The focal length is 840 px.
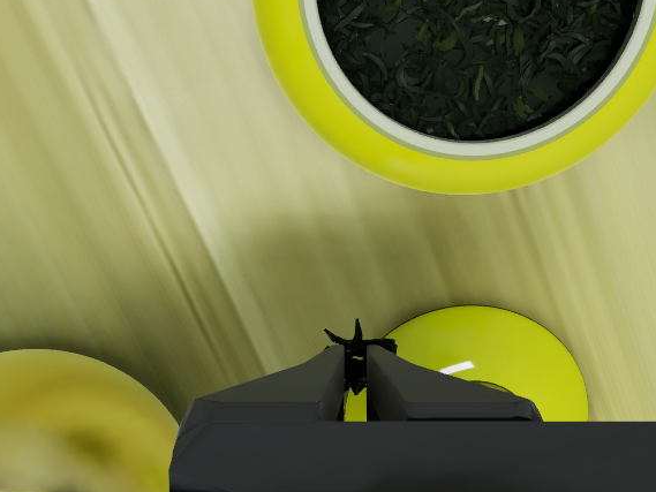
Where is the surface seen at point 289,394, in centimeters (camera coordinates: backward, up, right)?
(-12.4, -2.2, -0.6)

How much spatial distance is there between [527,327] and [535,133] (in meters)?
0.12

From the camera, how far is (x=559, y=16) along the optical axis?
0.24 m

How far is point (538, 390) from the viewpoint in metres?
0.33

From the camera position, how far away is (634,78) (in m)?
0.23

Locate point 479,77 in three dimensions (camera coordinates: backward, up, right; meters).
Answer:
(-0.247, 0.050, 0.044)

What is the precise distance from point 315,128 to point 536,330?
141 mm

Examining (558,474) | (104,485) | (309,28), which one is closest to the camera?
(558,474)

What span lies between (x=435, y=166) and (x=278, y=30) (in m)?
0.06

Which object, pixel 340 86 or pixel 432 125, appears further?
pixel 432 125

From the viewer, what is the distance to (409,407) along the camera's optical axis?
4.60 inches

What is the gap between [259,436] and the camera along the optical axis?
0.11 m

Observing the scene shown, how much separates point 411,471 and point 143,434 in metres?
0.21

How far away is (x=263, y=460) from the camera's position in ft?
0.36

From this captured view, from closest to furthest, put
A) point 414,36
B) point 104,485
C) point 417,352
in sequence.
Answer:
1. point 414,36
2. point 104,485
3. point 417,352

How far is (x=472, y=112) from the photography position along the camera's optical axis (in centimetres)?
25.1

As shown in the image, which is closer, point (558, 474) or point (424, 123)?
point (558, 474)

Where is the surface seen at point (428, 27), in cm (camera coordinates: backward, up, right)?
(-24.5, 6.4, 2.9)

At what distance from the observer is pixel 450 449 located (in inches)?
4.32

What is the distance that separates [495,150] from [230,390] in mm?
132

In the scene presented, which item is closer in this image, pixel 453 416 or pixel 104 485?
pixel 453 416

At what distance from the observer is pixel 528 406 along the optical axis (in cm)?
11.8

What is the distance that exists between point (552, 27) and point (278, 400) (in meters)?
0.17
